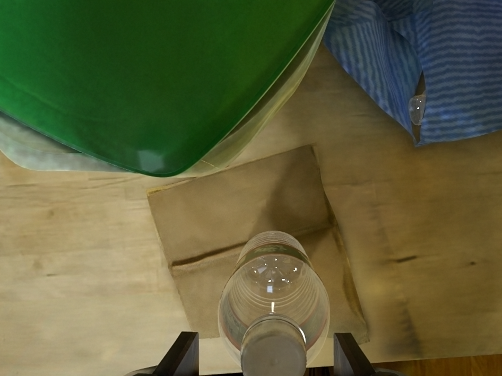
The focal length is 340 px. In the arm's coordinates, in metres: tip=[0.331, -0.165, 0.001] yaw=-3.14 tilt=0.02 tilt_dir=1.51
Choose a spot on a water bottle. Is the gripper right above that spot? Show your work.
Water bottle: at (291, 288)
Spot straight below the gripper: (268, 288)
Error right in the picture ~ 0.012 m
Error up in the picture ~ 0.020 m
Picture right, in the arm's axes = (cos(yaw), sin(yaw)) = (cos(-3.14), sin(-3.14)) = (-1.000, -0.002)
Picture up, in the arm's axes = (-sin(yaw), cos(yaw)) = (0.002, -1.000)
Move = error right * picture right + error up * picture up = 0.012 * (-1.000, -0.002) + 0.020 * (0.002, -1.000) = (-0.012, -0.020) m
New position = tip + move = (0.331, -0.165) + (-0.012, -0.020) = (0.319, -0.185) m
Distance to move = sqrt((-0.012)**2 + (-0.020)**2) = 0.023 m
Lined up (within 0.02 m)? 0.023 >= 0.02, so no
